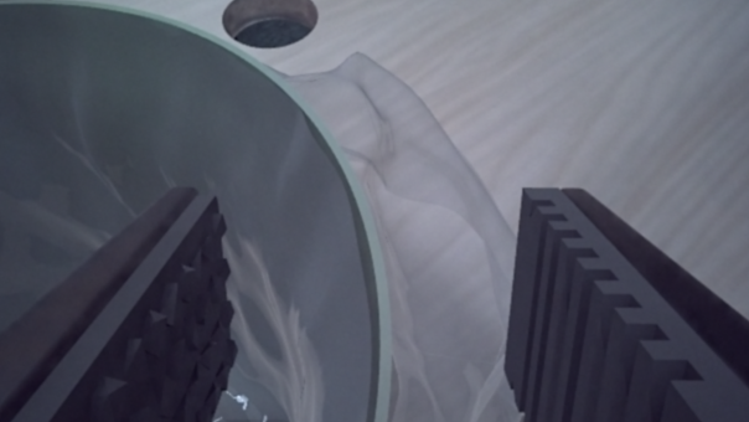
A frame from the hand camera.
The gap between the jaw tips and point (693,147) is about 24.6 cm.
Aligning the TCP with point (624,195) requires a shift to the right.
Counting only the direction the gripper points, point (682,124) is ahead of the jaw tips by 20.6 cm.
Compared with the fingertips, point (682,124) sits off to the side by 14.4 cm right.
